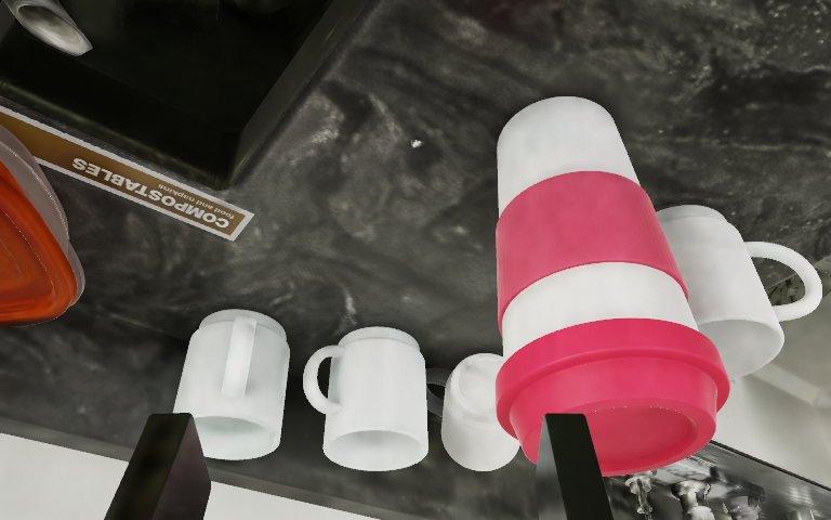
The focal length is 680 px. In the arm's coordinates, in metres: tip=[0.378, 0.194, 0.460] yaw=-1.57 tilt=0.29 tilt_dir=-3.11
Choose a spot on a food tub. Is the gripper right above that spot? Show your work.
Food tub: pixel (18, 164)
Where the gripper would land: above the image
Offset right in the image ≈ -0.187 m
Offset up in the image ≈ -0.114 m
Image right, in the arm's axes = (cos(yaw), sin(yaw)) = (cos(-1.57), sin(-1.57)) = (0.001, -1.000)
Image up, in the arm's axes = (-sin(yaw), cos(yaw)) = (1.000, 0.001)
Move = offset right * image right + offset up * image up = -0.187 * (0.001, -1.000) + (-0.114) * (1.000, 0.001) = (-0.114, 0.187) m
Goal = tip + move = (0.378, 0.194) + (-0.114, 0.187) = (0.264, 0.381) m
Distance to move = sqrt((-0.114)^2 + 0.187^2) = 0.219 m
Lined up (within 0.02 m)? 0.219 >= 0.02, so no
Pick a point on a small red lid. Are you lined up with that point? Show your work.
Small red lid: pixel (607, 374)
Where the gripper would land: above the image
Offset right in the image ≈ 0.080 m
Offset up in the image ≈ -0.102 m
Image right, in the arm's axes = (cos(yaw), sin(yaw)) = (cos(-1.57), sin(-1.57)) = (0.001, -1.000)
Image up, in the arm's axes = (-sin(yaw), cos(yaw)) = (1.000, 0.001)
Move = offset right * image right + offset up * image up = 0.080 * (0.001, -1.000) + (-0.102) * (1.000, 0.001) = (-0.102, -0.080) m
Goal = tip + move = (0.378, 0.194) + (-0.102, -0.080) = (0.276, 0.114) m
Distance to move = sqrt((-0.102)^2 + (-0.080)^2) = 0.130 m
Lined up (within 0.02 m)? 0.130 >= 0.02, so no
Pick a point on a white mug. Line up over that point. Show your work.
White mug: pixel (393, 366)
Where the gripper would land: above the image
Offset right in the image ≈ -0.007 m
Offset up in the image ≈ -0.328 m
Image right, in the arm's axes = (cos(yaw), sin(yaw)) = (cos(-1.57), sin(-1.57)) = (0.001, -1.000)
Image up, in the arm's axes = (-sin(yaw), cos(yaw)) = (1.000, 0.001)
Move = offset right * image right + offset up * image up = -0.007 * (0.001, -1.000) + (-0.328) * (1.000, 0.001) = (-0.328, 0.007) m
Goal = tip + move = (0.378, 0.194) + (-0.328, 0.007) = (0.050, 0.201) m
Distance to move = sqrt((-0.328)^2 + 0.007^2) = 0.328 m
Lined up before the move (within 0.02 m)? 0.328 >= 0.02, so no
